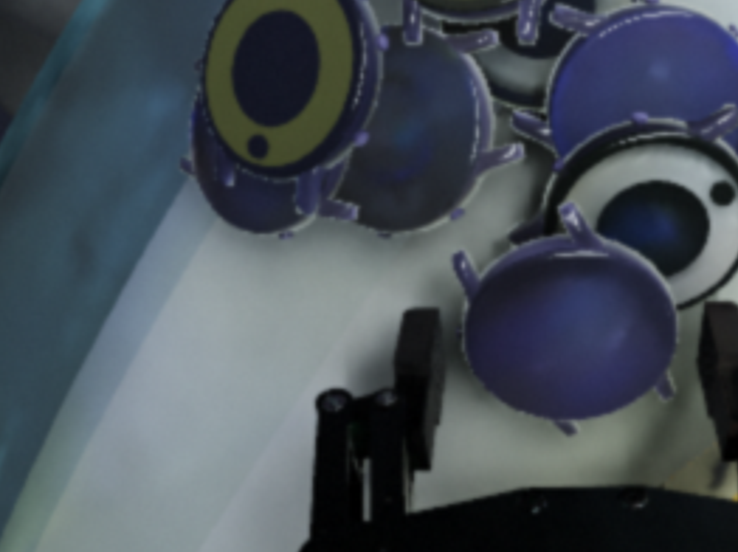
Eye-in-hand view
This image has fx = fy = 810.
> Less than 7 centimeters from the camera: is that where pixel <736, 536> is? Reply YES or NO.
NO.
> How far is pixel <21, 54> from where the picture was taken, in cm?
77.3 centimeters.
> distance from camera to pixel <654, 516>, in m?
0.119 meters.
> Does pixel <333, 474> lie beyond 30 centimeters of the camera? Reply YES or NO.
NO.
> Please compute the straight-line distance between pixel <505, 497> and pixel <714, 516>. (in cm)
3.4 centimeters.
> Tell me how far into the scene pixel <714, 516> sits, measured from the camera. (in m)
0.116 meters.
